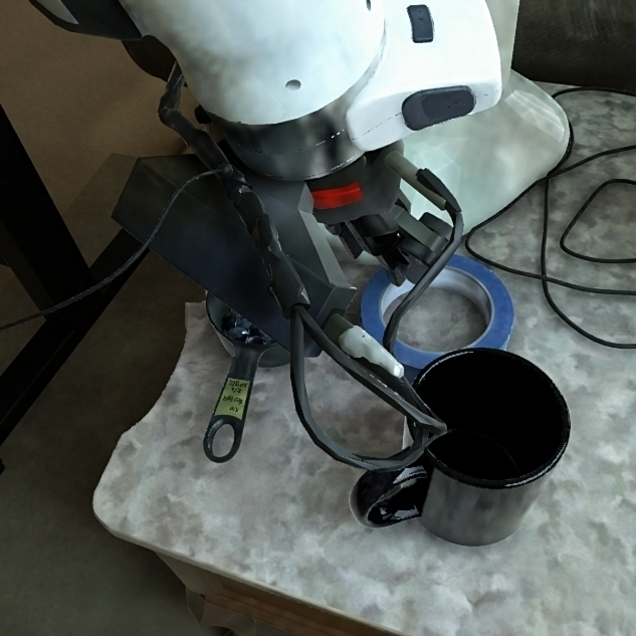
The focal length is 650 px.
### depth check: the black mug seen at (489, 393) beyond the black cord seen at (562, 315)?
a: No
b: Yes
a

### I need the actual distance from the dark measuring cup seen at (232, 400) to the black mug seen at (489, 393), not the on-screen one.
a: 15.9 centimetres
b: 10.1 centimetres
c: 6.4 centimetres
a

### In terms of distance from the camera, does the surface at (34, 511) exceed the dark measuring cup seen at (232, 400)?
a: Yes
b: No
a

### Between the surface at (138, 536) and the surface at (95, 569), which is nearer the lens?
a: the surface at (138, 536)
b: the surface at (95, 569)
a

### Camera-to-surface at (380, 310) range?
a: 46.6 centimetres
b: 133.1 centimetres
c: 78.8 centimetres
a

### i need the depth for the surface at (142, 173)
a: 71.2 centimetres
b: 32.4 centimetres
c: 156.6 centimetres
b

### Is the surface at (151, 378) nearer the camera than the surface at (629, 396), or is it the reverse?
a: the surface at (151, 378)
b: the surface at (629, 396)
b

